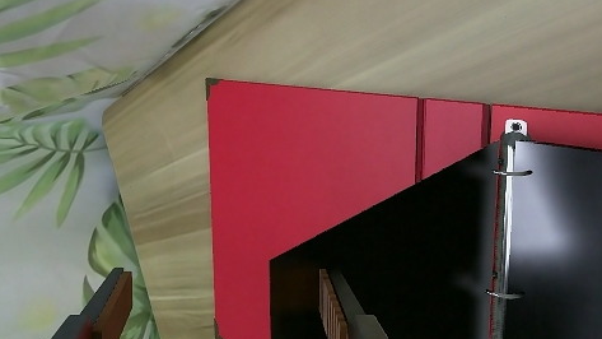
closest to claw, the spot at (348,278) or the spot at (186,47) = the spot at (348,278)
